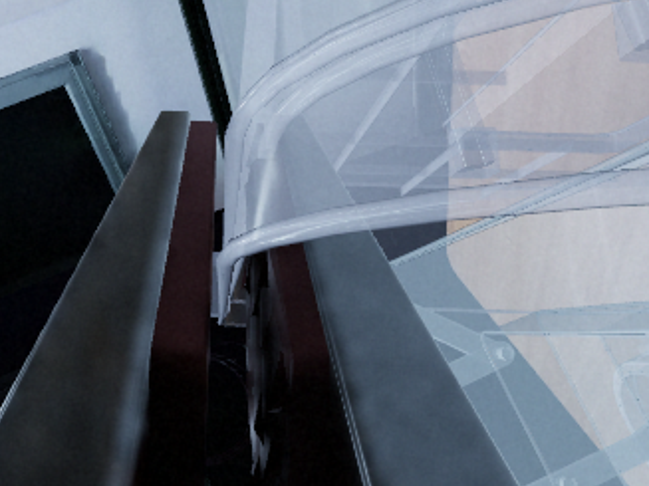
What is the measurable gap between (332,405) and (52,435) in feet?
0.045

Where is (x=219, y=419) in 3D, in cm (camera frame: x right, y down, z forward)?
(-29.7, 48.5, 183.5)

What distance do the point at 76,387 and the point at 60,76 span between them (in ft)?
4.898

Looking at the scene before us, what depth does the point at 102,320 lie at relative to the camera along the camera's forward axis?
34mm

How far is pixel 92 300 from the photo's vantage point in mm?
36

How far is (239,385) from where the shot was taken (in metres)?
1.871

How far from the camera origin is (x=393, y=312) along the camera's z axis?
0.038m

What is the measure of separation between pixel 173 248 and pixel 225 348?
1.789 m

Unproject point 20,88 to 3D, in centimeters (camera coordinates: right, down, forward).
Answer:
(-67.4, -34.1, 132.7)

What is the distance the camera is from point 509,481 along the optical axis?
2.8 centimetres

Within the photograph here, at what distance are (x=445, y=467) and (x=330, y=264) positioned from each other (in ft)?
0.054

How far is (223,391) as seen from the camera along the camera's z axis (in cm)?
185.9

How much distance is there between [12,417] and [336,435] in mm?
15

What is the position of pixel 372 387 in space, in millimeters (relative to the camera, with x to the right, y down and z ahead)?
(2, 7, 32)

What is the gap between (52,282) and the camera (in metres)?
1.468

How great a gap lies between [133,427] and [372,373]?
0.012 meters

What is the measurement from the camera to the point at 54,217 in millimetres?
1630

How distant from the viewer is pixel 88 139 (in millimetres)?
1515
